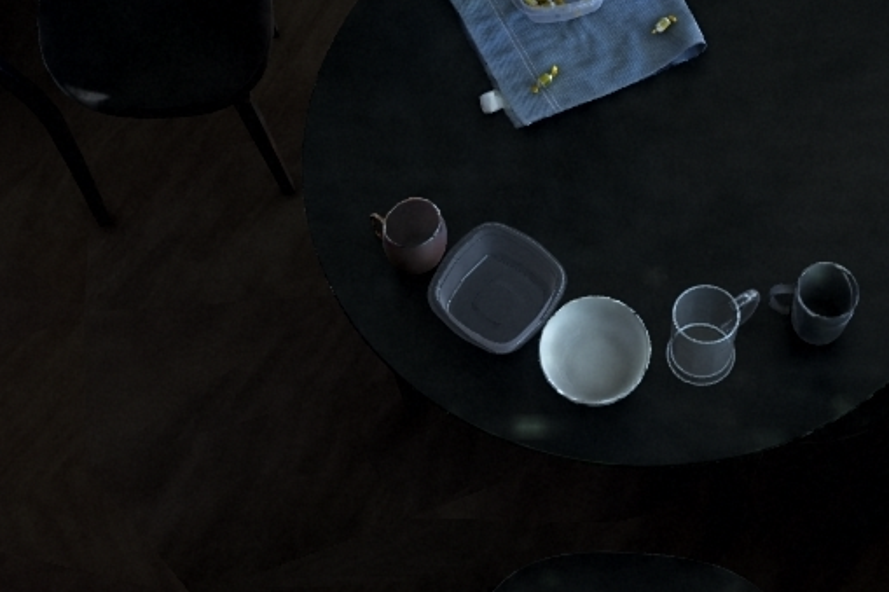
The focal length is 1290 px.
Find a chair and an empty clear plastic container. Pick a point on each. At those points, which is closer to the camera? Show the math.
Chair: pixel (177, 32), depth ≈ 252.8 cm
Empty clear plastic container: pixel (496, 271), depth ≈ 195.0 cm
Compare the depths: 195.0 < 252.8
Answer: empty clear plastic container
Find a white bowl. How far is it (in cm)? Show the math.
Pixel: (584, 358)
Edge pixels: (555, 311), (633, 389)
Span in the image = √((633 − 555)² + (389 − 311)²) = 110 px
Physical span ≈ 15.9 cm
Distance = focal length × physical span / span in the image = 1290 × 15.9 / 110 = 186.5 cm
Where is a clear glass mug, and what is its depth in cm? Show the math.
Pixel: (694, 311)
Edge pixels: (672, 316), (733, 340)
Span in the image = √((733 − 672)² + (340 − 316)²) = 66 px
Physical span ≈ 8.7 cm
Distance = focal length × physical span / span in the image = 1290 × 8.7 / 66 = 170.0 cm
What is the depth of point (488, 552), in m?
2.538
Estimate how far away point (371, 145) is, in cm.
205.5
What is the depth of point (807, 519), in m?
2.498
